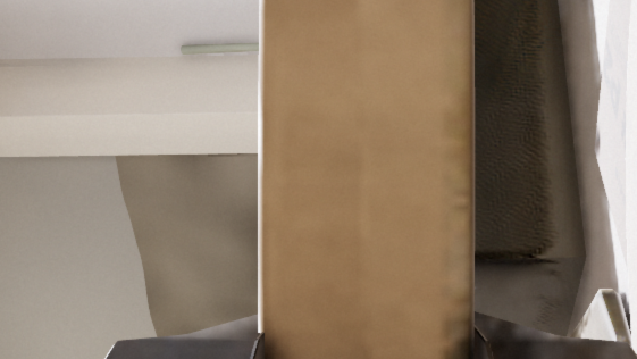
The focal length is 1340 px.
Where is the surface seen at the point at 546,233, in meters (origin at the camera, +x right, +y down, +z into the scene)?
(0.084, 0.020, 0.490)

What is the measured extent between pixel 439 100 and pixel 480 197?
0.387 metres

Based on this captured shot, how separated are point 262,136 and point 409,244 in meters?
0.016

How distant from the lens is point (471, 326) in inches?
4.68

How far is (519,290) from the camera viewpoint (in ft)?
1.660

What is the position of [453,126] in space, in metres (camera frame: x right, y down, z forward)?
(0.012, -0.005, 0.117)

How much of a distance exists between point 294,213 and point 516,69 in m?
0.425

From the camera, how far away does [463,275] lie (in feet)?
0.384

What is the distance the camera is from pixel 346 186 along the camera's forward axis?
4.60 inches

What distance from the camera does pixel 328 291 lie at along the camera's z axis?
0.117 metres

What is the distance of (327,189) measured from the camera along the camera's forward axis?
11.7 cm

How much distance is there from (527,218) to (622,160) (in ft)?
0.325

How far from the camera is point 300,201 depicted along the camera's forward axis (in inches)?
4.61

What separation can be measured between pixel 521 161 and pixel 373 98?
39.8 centimetres

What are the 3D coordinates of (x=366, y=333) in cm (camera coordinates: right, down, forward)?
(0.4, 1.3, 11.7)

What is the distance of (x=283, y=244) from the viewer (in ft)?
0.384

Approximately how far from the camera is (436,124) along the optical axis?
0.117 metres
